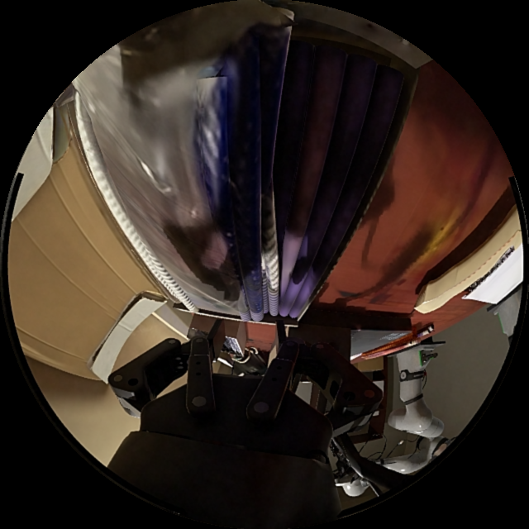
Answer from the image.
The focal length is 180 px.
Which one is the hand closer to, point 130,321 or point 189,319?
Answer: point 130,321
Fingertips to point 163,323: how far?
Answer: about 34.3 centimetres
